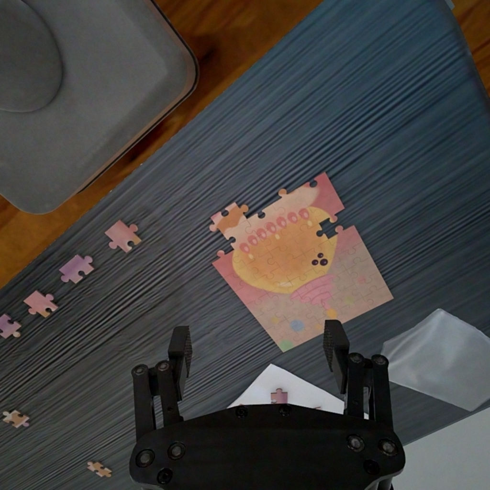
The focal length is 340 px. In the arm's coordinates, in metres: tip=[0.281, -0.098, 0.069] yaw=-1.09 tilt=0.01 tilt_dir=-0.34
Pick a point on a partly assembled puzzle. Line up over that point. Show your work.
Partly assembled puzzle: at (273, 267)
Spot straight below the gripper: (250, 258)
Gap right in the image ≈ 0.017 m
Gap up in the image ≈ -0.009 m
Image right, in the arm's axes = (cos(yaw), sin(yaw)) = (cos(-1.09), sin(-1.09)) = (0.462, -0.887)
Image up, in the arm's axes = (-sin(yaw), cos(yaw)) = (0.887, 0.462)
Move = gap right · image right + gap up · image up = 0.017 · (0.462, -0.887) + (-0.009) · (0.887, 0.462) = (0.000, -0.019) m
Target = tip + move = (0.281, -0.098) + (0.000, -0.019) = (0.281, -0.117) m
Length of the move = √(0.000² + (-0.019)²) = 0.019 m
Lined up already (within 0.02 m)? 0.019 < 0.02, so yes
